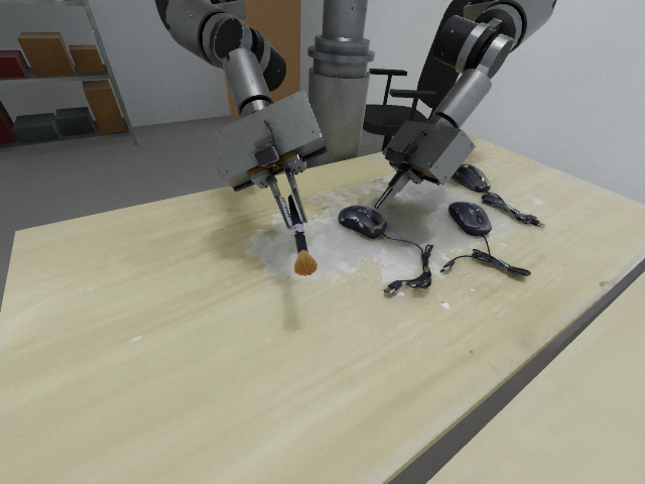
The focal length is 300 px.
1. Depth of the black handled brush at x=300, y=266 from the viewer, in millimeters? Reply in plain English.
The black handled brush at x=300, y=266 appears at a camera distance of 331 mm.
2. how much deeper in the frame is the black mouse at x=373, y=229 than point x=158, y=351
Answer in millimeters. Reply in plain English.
The depth offset of the black mouse at x=373, y=229 relative to point x=158, y=351 is 181 mm.
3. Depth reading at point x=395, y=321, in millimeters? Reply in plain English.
The camera sees point x=395, y=321 at a depth of 418 mm.
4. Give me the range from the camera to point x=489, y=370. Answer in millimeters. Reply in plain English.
Point x=489, y=370 appears at a camera distance of 369 mm.
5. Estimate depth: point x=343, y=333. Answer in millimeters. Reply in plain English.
Judging by eye, point x=343, y=333 is 398 mm from the camera.
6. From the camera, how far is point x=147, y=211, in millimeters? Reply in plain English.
From the lens, point x=147, y=211 is about 586 mm away.
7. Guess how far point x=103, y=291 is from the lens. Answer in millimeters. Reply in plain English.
Point x=103, y=291 has a depth from the camera of 428 mm.
